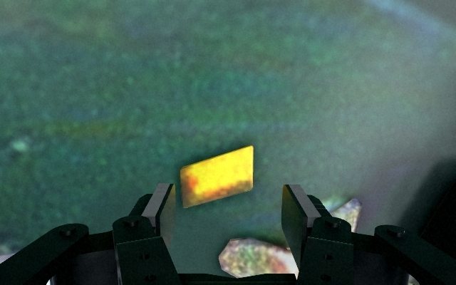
Measured only along the gripper's pointing direction, how far away from the fingertips is pixel (159, 5)? Answer: approximately 8.7 centimetres
Measured only along the gripper's pointing direction, how far away from the fingertips is pixel (126, 171)? Answer: approximately 7.7 centimetres
Measured only along the gripper's pointing direction, how far away from the fingertips is pixel (258, 125)? Answer: approximately 8.0 centimetres
Is the robot's tool lined up with pixel (126, 171), allowing 2.9 centimetres of error? Answer: no
need to line up on pixel (258, 125), how much each way Answer: right by 2.1 centimetres, up by 2.3 centimetres
